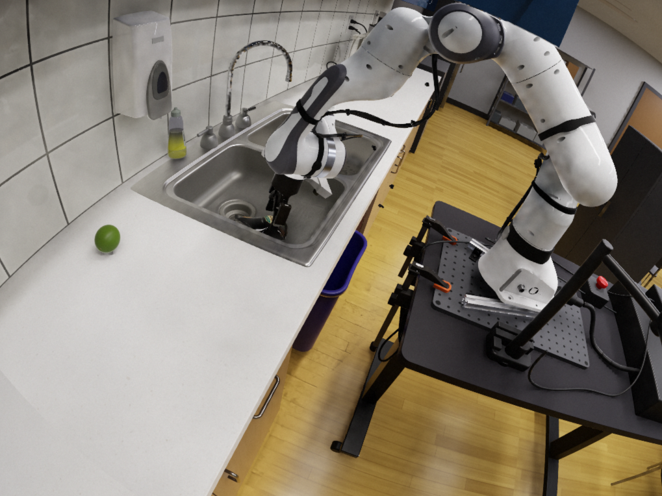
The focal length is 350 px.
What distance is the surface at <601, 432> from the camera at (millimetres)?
The camera is 961 mm from the surface at <601, 432>.
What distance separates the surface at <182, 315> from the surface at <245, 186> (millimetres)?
About 634 mm apart.
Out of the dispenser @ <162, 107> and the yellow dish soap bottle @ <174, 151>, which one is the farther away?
I'd go with the yellow dish soap bottle.
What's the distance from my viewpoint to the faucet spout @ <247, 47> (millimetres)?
Somewhere near 925 mm.
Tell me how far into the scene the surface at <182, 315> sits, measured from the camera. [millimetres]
Looks like 595 mm.
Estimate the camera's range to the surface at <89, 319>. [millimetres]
The surface at <89, 319> sits about 535 mm away.
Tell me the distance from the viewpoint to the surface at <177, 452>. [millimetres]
It's 417 mm away.
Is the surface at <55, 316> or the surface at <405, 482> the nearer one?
The surface at <55, 316>, by the look of it.
